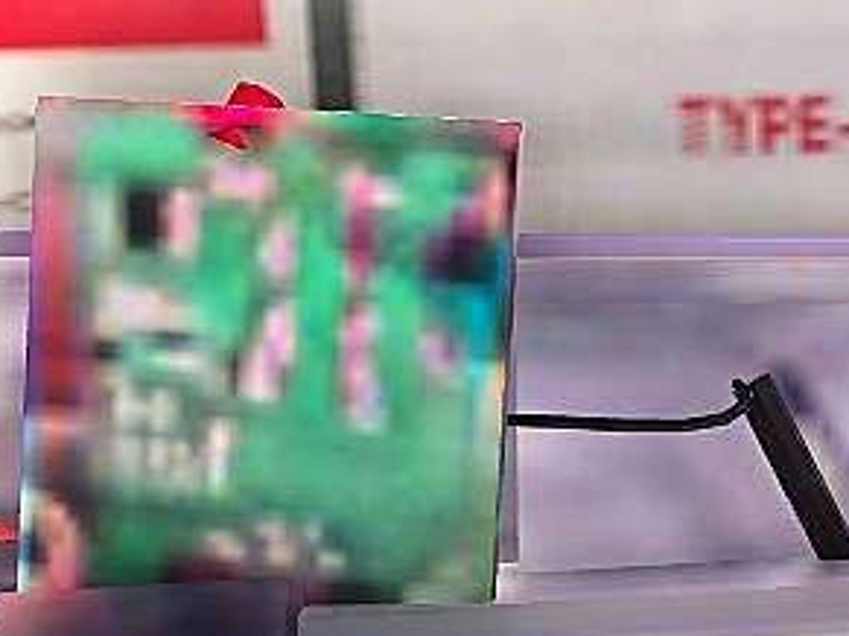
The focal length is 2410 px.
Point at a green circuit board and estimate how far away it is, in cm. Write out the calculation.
Pixel: (226, 287)
Edges: (26, 331), (510, 356)
Span in the image = √((510 - 26)² + (356 - 331)²) = 485 px
Physical span ≈ 4.2 cm
Depth = focal length × physical span / span in the image = 2410 × 4.2 / 485 = 20.9 cm
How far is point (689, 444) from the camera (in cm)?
23.0
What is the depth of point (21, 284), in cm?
22.3
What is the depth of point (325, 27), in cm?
23.4
